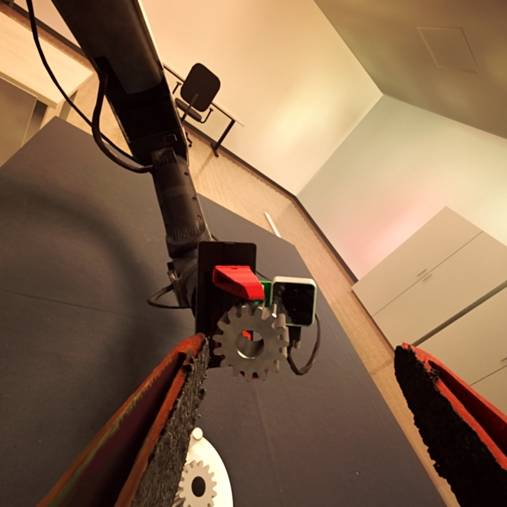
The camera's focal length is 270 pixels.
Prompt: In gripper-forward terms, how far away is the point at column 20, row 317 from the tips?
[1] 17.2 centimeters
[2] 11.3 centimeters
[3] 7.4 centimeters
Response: 1

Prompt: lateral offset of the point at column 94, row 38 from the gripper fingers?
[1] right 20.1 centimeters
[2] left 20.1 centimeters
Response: 2

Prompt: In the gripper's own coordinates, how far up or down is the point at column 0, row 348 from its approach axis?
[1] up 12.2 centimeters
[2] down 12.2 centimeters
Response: 2

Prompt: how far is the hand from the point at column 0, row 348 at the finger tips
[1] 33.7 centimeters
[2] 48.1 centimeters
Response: 1

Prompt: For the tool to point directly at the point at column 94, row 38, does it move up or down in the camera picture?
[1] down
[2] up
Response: 2

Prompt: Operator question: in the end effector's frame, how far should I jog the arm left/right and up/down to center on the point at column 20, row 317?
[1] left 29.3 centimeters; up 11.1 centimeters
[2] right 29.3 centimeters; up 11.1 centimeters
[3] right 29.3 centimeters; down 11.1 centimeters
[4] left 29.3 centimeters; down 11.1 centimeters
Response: 4

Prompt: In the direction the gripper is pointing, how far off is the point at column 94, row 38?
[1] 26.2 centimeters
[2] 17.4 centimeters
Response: 1

